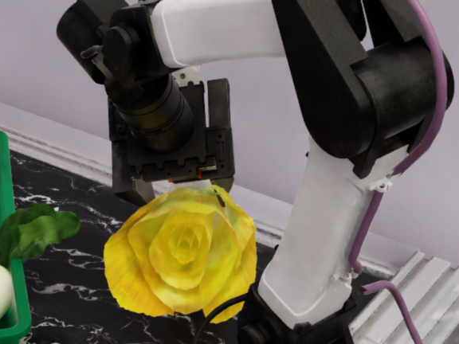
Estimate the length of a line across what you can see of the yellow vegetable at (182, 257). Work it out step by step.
True size ≈ 14.6 cm
Edges: (119, 306), (244, 211)
Size in pixels = √((244 − 119)² + (306 − 211)²) = 157 px
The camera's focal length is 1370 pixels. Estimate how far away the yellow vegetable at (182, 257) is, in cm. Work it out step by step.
Depth = focal length × true size ÷ size in pixels = 1370 × 14.6 ÷ 157 = 127.4 cm
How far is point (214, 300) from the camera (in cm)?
127.8
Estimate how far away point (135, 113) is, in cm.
117.2
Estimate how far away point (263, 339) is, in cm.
110.9
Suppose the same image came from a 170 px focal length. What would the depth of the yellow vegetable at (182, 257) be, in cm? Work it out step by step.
Depth = focal length × true size ÷ size in pixels = 170 × 14.6 ÷ 157 = 15.8 cm
